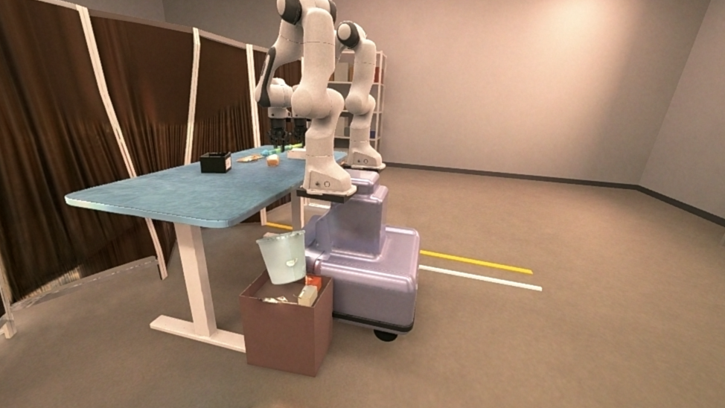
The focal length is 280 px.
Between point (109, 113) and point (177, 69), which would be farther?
point (177, 69)

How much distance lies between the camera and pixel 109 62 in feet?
4.544

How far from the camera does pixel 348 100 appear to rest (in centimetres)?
139.1

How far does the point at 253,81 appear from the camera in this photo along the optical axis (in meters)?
2.114

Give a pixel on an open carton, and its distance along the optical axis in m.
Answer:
(271, 305), 1.081 m

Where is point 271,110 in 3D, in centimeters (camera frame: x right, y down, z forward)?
(-45.0, -45.2, 134.3)

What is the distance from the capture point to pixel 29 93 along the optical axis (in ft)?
3.732

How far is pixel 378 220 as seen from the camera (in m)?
1.304

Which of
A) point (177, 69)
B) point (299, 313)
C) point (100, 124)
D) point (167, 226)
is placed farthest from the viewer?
point (167, 226)

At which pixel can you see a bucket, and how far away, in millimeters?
(279,247), 1107 millimeters

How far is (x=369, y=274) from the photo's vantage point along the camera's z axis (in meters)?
1.225

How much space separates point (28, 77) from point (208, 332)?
1307 mm

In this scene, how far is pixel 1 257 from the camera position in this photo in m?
1.196

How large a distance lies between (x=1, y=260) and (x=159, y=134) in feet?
2.912

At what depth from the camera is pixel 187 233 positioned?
3.670ft

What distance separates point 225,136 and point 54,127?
964 millimetres

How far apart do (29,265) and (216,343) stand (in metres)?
0.931

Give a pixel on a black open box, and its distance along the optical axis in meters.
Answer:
(225, 166), 1.362 meters

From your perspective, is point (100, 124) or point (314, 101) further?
point (100, 124)

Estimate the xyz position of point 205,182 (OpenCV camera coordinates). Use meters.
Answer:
(-0.699, -0.093, 1.217)
